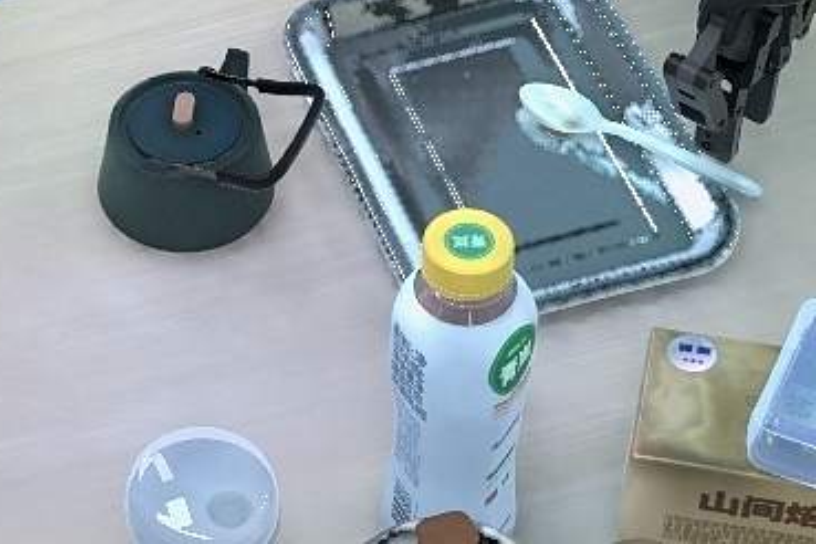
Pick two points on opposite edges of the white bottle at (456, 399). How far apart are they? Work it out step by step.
Actual size ≈ 5.9 cm
Edges: (393, 397), (523, 403)
Size in the image = √((523 − 393)² + (403 − 397)²) = 130 px
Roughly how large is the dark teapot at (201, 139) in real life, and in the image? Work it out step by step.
Actual size ≈ 12.3 cm
Edges: (148, 247), (246, 51)
Size in the image = √((246 − 148)² + (247 − 51)²) = 219 px
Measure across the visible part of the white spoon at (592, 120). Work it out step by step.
Actual size ≈ 12.5 cm
Edges: (519, 95), (729, 168)
Size in the image = √((729 − 519)² + (168 − 95)²) = 222 px
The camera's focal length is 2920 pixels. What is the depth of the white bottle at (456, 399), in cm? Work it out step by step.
Depth = focal length × actual size / size in the image = 2920 × 5.9 / 130 = 132.5 cm
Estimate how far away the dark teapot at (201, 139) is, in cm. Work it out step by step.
Depth = focal length × actual size / size in the image = 2920 × 12.3 / 219 = 164.0 cm
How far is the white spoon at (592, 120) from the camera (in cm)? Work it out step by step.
Depth = focal length × actual size / size in the image = 2920 × 12.5 / 222 = 164.4 cm
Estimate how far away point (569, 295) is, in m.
1.506
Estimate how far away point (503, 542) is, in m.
1.237
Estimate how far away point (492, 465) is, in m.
1.349
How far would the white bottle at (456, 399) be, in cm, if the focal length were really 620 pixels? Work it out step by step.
Depth = focal length × actual size / size in the image = 620 × 5.9 / 130 = 28.1 cm
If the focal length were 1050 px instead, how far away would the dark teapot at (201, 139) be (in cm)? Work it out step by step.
Depth = focal length × actual size / size in the image = 1050 × 12.3 / 219 = 59.0 cm
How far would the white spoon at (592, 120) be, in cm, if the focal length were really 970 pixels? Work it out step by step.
Depth = focal length × actual size / size in the image = 970 × 12.5 / 222 = 54.6 cm
